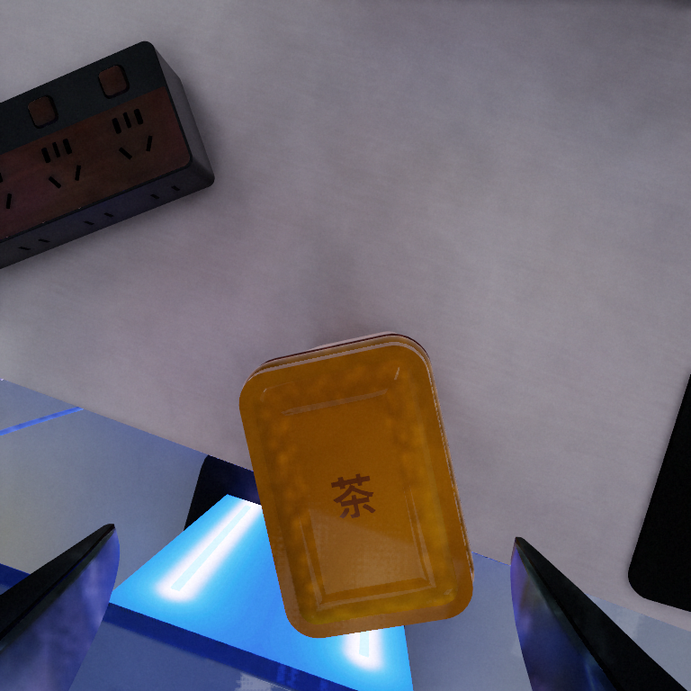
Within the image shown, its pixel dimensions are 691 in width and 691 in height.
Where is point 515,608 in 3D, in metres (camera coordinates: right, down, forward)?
(0.035, 0.054, 0.092)

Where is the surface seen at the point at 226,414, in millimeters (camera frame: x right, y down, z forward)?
(-71, 41, 266)

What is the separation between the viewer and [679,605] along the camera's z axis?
0.810 ft

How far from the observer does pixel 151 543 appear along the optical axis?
42.23 inches

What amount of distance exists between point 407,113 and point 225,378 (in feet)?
0.605

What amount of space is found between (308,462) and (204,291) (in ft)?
0.549

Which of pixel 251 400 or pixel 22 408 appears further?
pixel 22 408

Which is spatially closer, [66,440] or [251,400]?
[251,400]

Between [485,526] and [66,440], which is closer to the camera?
[485,526]

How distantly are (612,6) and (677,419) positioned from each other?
226 millimetres

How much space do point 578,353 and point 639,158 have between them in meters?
0.110

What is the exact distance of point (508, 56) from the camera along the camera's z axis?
243 mm

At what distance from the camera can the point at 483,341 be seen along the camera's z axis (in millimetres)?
251

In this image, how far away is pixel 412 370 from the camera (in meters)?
0.125

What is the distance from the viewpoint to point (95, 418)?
1.069 m

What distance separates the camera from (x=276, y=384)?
128 mm

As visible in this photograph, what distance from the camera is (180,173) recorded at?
0.231 m
